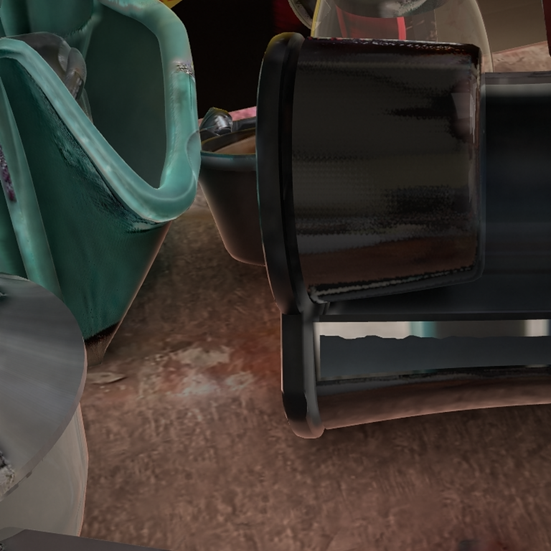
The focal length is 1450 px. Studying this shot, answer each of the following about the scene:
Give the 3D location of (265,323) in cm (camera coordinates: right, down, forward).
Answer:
(-0.6, 2.8, 84.8)

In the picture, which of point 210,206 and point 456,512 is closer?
point 456,512

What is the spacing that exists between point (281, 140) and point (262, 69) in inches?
1.47

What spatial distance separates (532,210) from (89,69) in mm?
429

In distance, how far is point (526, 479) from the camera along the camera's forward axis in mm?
712

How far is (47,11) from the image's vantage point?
3.410ft

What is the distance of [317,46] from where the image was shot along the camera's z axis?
2.162 feet

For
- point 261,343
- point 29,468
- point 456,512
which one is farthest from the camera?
point 261,343

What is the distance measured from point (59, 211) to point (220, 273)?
0.154m

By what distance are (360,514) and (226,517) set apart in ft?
0.221

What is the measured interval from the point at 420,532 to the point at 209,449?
0.130 meters

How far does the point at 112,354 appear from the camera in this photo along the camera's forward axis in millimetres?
847

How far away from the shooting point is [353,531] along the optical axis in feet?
2.297

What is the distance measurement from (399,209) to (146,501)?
0.714 feet

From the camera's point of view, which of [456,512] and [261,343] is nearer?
[456,512]

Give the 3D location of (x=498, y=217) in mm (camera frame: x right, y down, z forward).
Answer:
(116, -30, 750)

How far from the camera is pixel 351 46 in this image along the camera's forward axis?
0.659 meters

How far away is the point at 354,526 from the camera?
703mm

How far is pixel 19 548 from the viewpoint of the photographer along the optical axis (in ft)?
2.100

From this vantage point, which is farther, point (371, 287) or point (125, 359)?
point (125, 359)

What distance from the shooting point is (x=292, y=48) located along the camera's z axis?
66.8cm

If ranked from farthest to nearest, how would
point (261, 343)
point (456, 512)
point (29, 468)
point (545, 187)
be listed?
point (261, 343)
point (545, 187)
point (456, 512)
point (29, 468)

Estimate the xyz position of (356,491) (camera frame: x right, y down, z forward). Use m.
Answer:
(0.041, 0.108, 0.723)
